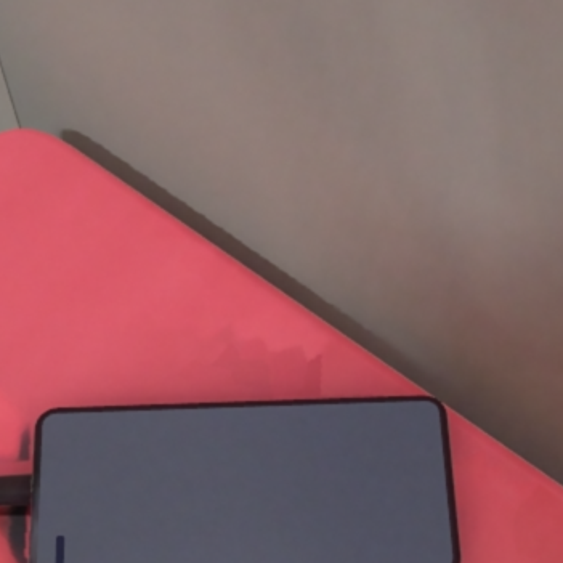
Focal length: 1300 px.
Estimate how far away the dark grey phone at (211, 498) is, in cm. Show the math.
Physical size: about 15.5 cm
Opposite edges: (30, 506), (455, 488)
Apparent size = sqrt((455 - 30)^2 + (506 - 488)^2) = 425 px
Distance from the camera = focal length * physical size / apparent size = 1300 * 15.5 / 425 = 47.4 cm
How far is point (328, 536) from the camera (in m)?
0.473
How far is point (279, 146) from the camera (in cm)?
47.7
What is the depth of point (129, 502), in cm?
47.6
